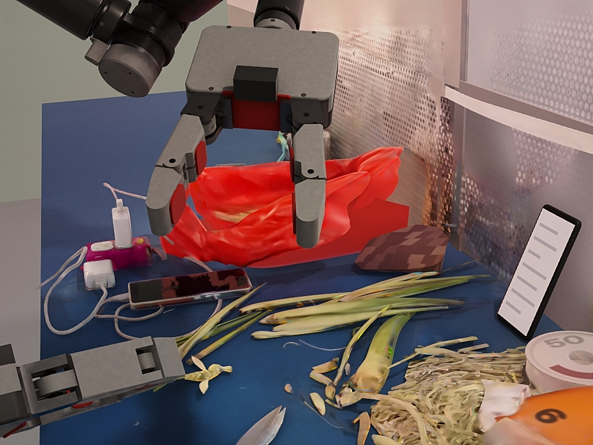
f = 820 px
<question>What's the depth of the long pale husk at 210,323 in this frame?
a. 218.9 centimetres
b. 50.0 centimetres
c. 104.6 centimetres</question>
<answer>c</answer>
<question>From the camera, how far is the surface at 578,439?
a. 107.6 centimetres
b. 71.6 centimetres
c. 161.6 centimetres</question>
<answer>b</answer>
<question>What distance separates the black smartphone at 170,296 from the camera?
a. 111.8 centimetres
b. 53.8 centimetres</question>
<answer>a</answer>
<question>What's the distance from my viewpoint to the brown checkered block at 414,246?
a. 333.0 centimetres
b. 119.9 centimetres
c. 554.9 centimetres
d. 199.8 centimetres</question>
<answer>b</answer>
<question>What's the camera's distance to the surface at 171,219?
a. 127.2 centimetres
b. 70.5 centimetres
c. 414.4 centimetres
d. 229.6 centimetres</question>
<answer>b</answer>
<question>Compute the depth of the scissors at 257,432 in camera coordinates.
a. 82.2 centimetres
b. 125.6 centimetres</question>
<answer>a</answer>
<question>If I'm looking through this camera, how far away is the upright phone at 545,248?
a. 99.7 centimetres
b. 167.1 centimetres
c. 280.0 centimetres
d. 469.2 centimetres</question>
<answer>a</answer>
